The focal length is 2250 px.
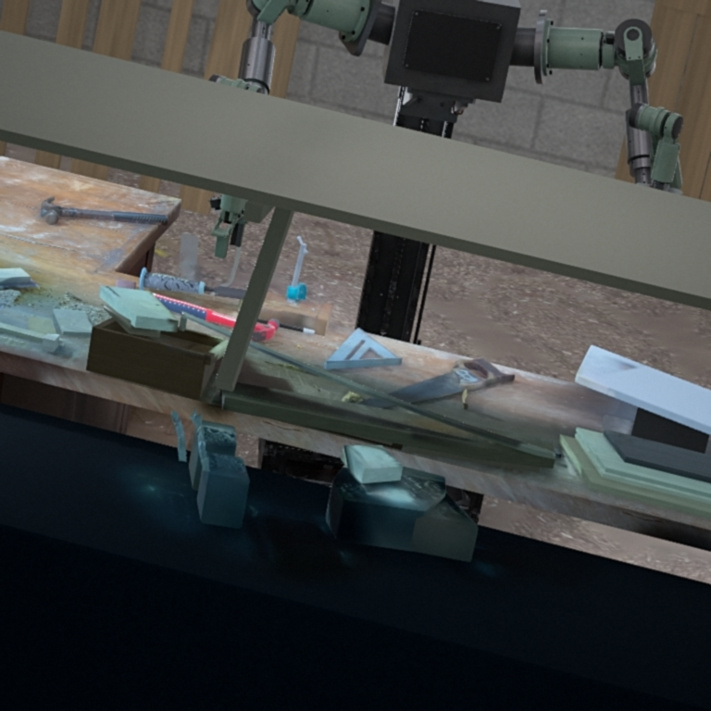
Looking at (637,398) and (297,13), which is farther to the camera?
(297,13)

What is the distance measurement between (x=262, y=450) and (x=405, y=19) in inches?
43.35

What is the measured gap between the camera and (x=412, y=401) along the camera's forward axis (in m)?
4.471

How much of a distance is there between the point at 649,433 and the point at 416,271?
1.177m

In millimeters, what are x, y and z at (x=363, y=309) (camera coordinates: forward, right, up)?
(5551, 19, 113)

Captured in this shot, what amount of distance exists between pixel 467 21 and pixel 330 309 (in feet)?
2.492

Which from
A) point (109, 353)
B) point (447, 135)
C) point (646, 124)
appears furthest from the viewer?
point (447, 135)

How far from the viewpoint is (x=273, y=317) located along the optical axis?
4.730m

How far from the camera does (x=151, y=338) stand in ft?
14.447

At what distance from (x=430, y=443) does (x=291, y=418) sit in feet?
0.869

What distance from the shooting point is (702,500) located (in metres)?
4.243

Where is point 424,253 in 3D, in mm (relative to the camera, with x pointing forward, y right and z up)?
(5498, 168, 250)

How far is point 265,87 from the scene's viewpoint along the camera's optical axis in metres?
4.917

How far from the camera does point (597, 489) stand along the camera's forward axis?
424.0cm

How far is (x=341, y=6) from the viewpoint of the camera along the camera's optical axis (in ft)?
16.471

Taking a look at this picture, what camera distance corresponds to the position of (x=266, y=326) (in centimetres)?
465.3

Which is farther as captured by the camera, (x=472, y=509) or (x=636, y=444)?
(x=472, y=509)
